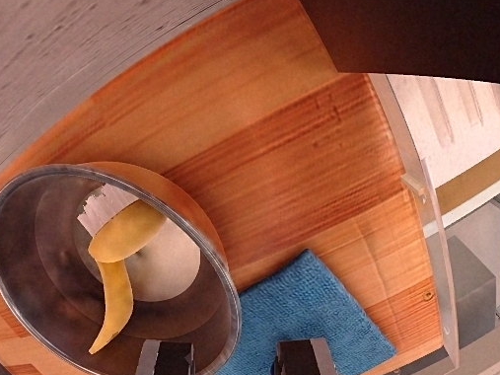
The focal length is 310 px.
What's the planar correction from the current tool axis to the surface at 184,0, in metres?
0.015 to the left, 0.106 up
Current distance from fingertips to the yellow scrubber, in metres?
0.056
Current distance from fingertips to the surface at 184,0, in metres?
0.110
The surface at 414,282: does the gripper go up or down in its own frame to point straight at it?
down
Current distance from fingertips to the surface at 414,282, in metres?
0.115
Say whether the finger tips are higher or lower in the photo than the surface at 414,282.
lower
